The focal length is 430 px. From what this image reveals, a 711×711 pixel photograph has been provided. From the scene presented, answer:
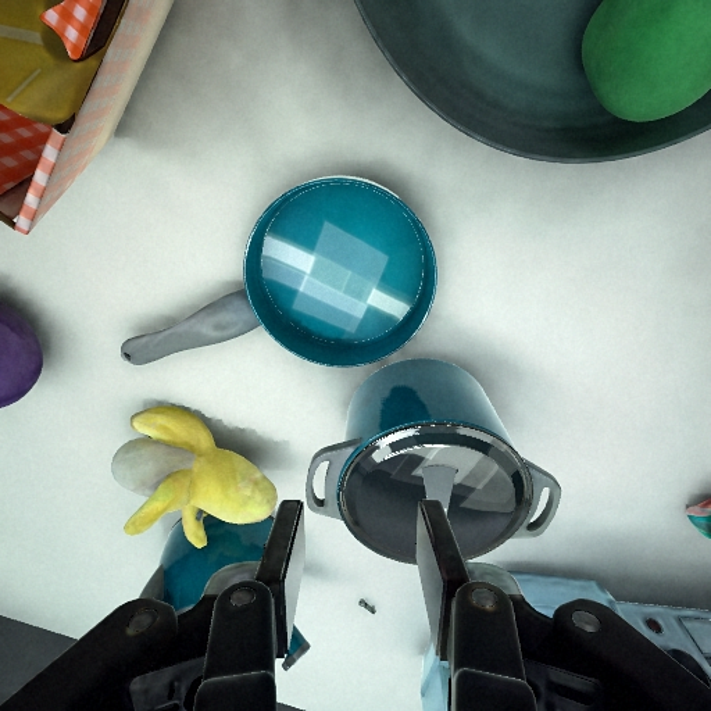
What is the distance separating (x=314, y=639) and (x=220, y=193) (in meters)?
0.45

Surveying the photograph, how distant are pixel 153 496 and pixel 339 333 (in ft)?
0.52

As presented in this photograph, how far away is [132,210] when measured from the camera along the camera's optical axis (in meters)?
0.26

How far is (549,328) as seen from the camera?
11.41 inches

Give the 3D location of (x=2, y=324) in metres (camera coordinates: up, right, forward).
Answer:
(0.020, -0.221, 0.267)

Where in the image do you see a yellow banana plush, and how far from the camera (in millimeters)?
(200, 468), 301 millimeters

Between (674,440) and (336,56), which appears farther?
(674,440)

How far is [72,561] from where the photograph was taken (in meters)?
0.41

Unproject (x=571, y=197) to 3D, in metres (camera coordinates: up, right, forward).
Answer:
(0.093, 0.127, 0.252)

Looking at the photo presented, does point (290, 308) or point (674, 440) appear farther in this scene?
point (674, 440)

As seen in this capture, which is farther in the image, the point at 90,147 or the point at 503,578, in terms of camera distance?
the point at 90,147

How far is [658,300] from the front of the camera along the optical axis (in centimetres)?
27.9

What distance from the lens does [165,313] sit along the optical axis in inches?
11.42

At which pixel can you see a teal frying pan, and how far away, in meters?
[340, 250], 0.265 meters

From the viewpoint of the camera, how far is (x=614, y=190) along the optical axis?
24.9 cm

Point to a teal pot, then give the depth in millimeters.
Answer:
(388,402), 256 millimeters

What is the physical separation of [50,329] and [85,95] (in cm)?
20.4

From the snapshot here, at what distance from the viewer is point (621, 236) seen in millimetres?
261

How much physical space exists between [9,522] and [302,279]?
36.1 cm

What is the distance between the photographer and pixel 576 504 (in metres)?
0.36
